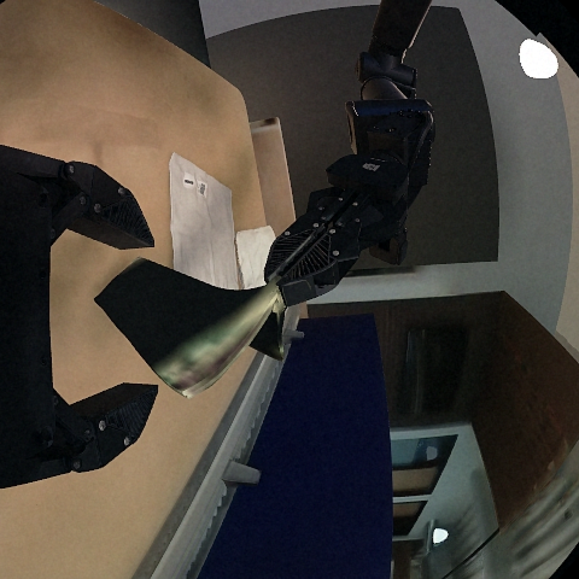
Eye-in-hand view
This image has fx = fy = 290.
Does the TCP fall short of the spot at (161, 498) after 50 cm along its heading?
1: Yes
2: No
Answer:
2
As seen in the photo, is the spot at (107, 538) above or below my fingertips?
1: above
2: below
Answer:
2
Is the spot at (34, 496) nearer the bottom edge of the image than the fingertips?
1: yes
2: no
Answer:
1
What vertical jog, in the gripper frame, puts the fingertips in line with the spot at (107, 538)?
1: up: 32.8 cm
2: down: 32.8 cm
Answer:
2
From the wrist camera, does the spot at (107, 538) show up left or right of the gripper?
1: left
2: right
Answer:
1
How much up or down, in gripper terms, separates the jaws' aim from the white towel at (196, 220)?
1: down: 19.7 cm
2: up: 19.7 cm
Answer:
2
